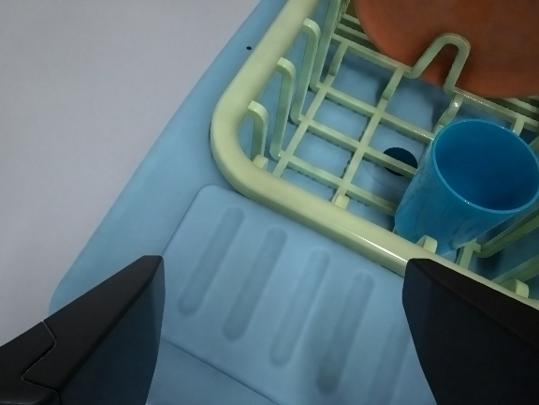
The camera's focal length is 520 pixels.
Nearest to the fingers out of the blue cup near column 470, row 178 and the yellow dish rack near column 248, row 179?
yellow dish rack
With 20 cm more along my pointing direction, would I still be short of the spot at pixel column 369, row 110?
No
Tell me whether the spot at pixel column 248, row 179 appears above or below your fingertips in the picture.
Above
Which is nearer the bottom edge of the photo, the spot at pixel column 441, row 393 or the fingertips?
The spot at pixel column 441, row 393
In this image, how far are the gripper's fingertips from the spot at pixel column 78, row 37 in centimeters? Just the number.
28.0
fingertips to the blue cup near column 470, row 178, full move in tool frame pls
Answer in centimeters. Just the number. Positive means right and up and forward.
9.0, -1.8, 11.7
